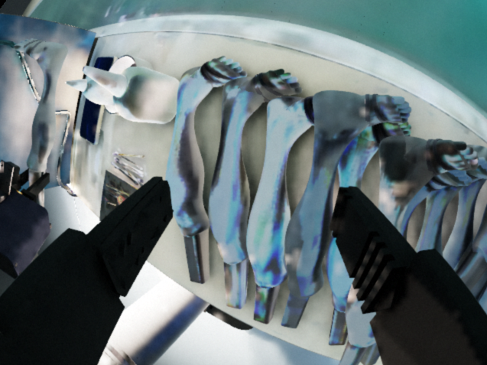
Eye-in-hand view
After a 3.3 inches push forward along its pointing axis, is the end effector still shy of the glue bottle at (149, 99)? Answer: Yes
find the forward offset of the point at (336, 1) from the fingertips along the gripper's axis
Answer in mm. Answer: Approximately 167 millimeters
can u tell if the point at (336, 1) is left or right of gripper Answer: Right
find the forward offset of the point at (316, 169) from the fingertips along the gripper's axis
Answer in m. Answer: Approximately 0.08 meters
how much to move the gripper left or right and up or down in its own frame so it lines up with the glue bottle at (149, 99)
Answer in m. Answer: 0.11 meters to the left / 0.04 meters up
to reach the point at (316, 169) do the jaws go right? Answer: Yes
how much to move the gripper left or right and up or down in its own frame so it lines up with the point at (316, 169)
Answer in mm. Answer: 42 millimeters to the right / 16 millimeters down
